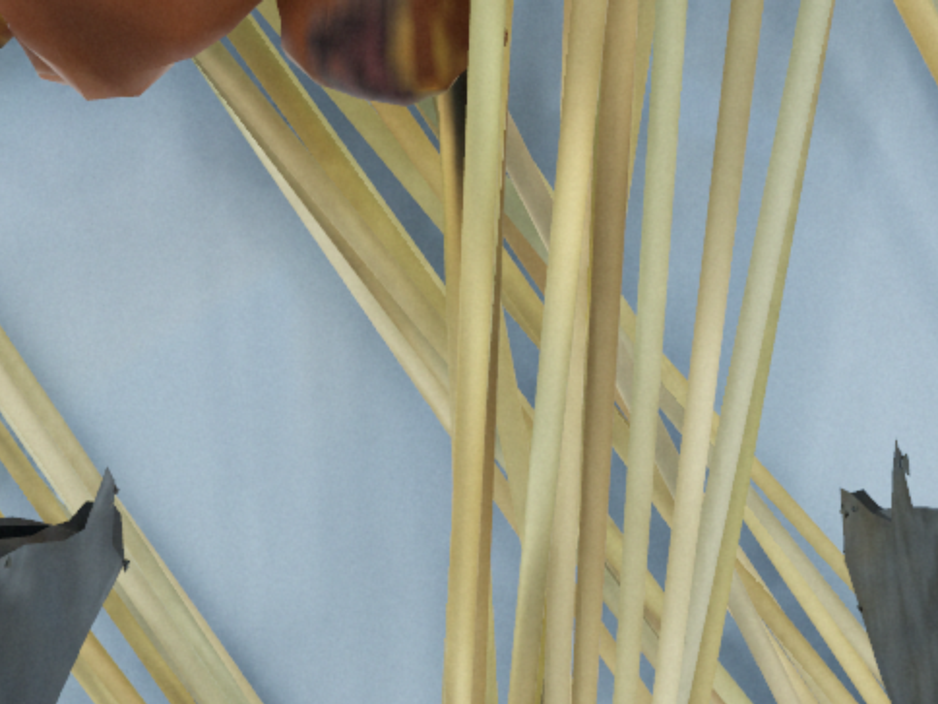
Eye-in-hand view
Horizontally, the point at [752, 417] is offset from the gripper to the right.
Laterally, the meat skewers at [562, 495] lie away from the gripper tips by 0.3 inches to the right.
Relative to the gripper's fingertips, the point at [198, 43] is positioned 0.9 inches to the left, 1.3 inches up and 0.3 inches forward.
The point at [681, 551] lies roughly 1.5 inches from the fingertips.
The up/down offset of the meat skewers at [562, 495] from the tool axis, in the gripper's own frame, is 0.5 inches down.
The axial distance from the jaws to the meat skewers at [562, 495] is 0.7 inches.
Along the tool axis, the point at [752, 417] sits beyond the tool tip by 1.2 inches.
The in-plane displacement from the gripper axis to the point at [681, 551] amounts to 0.8 inches to the right and 0.8 inches down.
